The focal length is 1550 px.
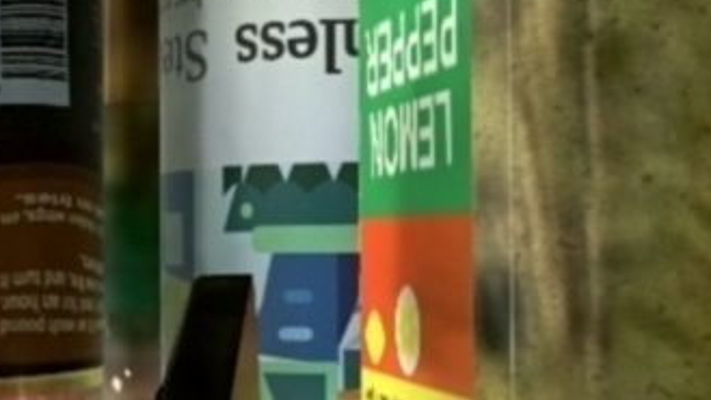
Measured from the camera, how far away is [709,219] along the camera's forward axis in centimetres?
13.9

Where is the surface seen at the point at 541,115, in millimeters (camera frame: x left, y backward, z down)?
(-16, -136, -7)

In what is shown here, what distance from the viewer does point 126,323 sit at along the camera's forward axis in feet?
1.017

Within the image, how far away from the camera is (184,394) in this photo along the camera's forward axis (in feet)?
0.425

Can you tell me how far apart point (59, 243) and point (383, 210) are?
0.085 meters

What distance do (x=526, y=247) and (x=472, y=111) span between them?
0.014 m

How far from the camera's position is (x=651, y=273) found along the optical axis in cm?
13.8

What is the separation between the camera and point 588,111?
0.137 meters

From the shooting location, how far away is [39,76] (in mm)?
238

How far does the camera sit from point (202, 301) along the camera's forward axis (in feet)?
0.480

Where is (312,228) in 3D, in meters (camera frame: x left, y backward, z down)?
(0.007, -0.249, 0.005)

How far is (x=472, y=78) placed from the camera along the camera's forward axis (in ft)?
0.467

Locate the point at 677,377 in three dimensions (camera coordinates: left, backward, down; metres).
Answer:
(-0.029, -0.138, 0.016)

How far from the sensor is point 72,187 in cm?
24.4
